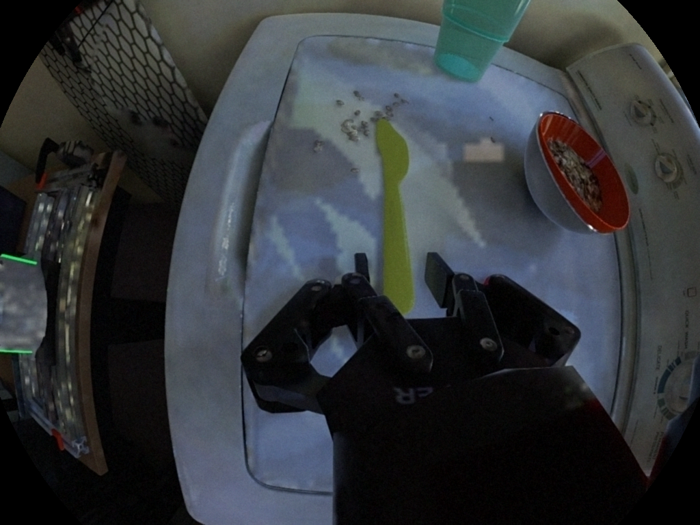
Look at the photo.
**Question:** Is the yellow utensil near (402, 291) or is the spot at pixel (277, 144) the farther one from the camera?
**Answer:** The spot at pixel (277, 144)

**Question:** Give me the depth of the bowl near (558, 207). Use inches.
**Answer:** Approx. 5.9 inches

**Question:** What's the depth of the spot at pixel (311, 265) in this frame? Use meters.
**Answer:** Approx. 0.188 meters

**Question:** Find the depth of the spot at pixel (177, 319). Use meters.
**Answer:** Approx. 0.180 meters

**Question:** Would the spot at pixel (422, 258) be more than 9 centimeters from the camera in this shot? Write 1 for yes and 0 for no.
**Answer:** 1

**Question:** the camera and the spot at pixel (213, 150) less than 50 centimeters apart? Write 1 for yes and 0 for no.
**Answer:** 1

